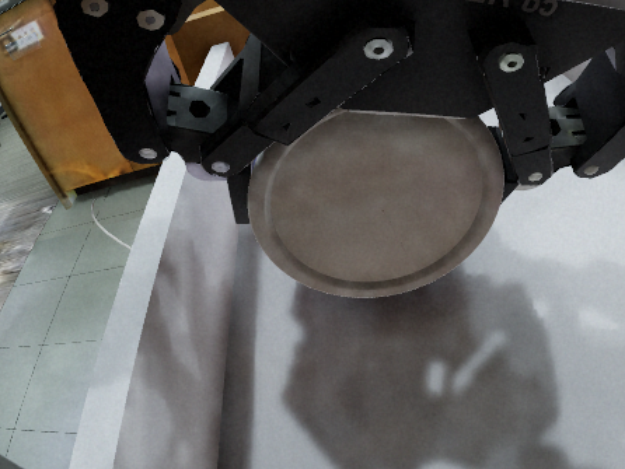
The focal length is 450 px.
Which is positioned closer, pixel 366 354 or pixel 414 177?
pixel 414 177

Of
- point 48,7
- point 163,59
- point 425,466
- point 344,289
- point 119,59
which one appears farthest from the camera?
point 48,7

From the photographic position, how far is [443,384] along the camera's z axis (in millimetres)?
136

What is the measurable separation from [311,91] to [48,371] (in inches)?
53.31

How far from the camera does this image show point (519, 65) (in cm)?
7.1

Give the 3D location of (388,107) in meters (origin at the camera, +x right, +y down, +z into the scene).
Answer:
(0.017, -0.028, 0.096)

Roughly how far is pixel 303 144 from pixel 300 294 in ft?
0.259

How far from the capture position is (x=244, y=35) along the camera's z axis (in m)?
0.270

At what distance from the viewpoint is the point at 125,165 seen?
5.431ft

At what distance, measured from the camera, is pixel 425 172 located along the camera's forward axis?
0.122 m

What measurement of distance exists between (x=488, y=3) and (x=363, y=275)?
98 mm

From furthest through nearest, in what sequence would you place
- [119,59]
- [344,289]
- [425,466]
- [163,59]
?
[344,289] → [425,466] → [163,59] → [119,59]

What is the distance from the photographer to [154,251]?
0.127m

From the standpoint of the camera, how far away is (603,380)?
12.0cm

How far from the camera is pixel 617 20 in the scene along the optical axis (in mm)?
66

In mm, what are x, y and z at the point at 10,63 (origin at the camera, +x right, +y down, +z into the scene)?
(-1115, -636, 1299)

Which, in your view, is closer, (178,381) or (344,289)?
(178,381)

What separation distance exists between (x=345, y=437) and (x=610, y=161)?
0.116 meters

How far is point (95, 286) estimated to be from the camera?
52.73 inches

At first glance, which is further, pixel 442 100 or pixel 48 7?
pixel 48 7

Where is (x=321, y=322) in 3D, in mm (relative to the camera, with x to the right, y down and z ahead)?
(4, 33, 166)

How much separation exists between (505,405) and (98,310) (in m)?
1.352

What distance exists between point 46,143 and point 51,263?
494 mm
